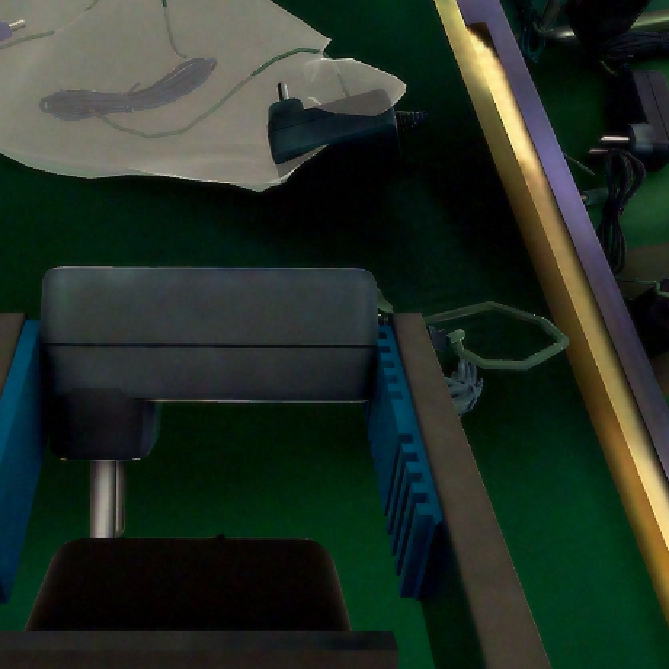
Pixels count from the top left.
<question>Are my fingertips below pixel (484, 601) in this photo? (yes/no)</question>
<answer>No</answer>
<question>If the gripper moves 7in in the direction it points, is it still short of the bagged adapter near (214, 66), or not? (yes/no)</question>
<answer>Yes</answer>
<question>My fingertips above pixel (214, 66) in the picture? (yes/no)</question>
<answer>No</answer>
